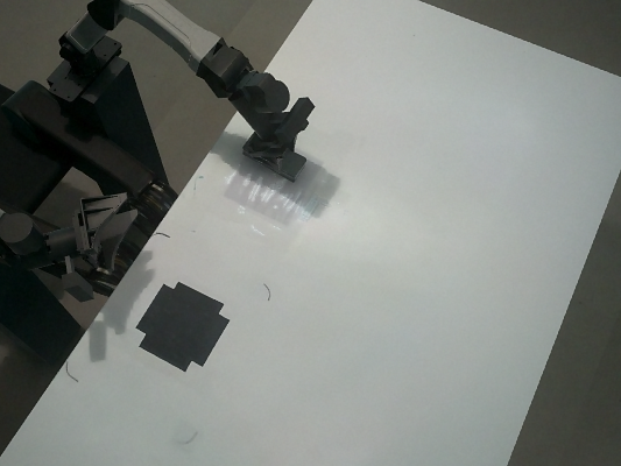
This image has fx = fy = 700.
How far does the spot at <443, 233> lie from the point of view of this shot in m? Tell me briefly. About 1.40 m from the camera.
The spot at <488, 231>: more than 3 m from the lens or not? No
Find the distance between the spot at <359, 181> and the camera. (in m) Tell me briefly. Maybe 1.45 m.
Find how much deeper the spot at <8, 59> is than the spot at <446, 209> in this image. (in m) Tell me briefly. Estimated 1.10 m.
